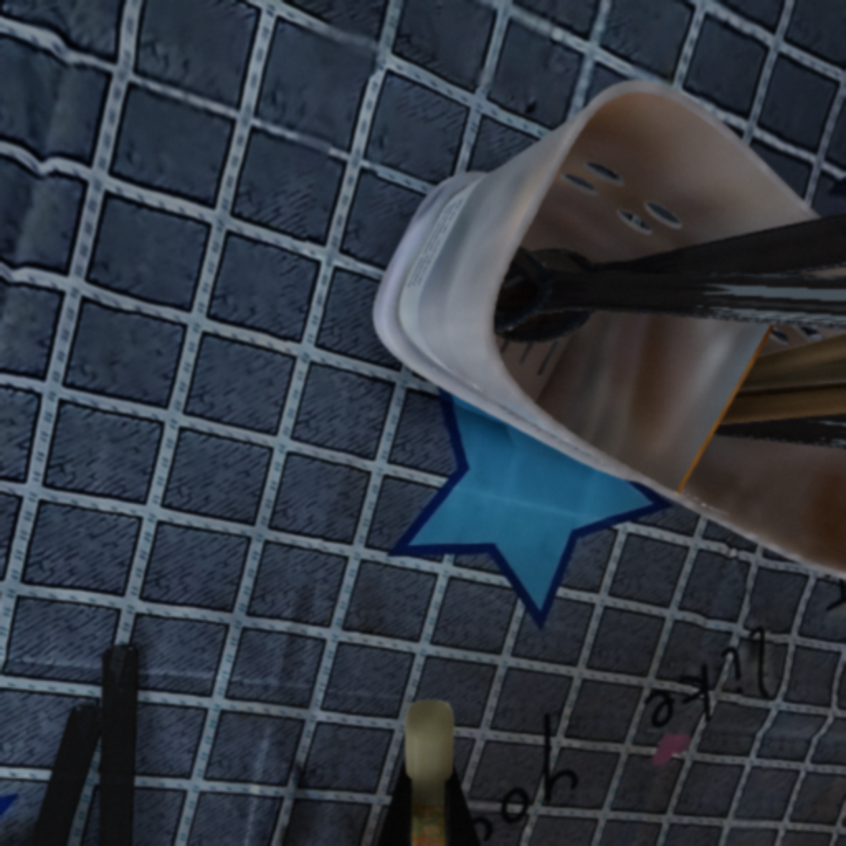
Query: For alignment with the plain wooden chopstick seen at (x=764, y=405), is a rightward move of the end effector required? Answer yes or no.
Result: yes
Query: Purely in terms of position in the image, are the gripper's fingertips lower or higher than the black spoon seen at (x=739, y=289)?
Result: lower
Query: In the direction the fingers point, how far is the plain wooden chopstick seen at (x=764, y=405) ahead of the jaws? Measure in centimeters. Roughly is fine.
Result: ~11 centimeters
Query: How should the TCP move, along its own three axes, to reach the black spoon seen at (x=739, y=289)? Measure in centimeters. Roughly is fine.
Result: right by 9 centimeters, up by 6 centimeters, forward by 10 centimeters
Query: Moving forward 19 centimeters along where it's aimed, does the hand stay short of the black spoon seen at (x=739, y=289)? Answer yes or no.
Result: no
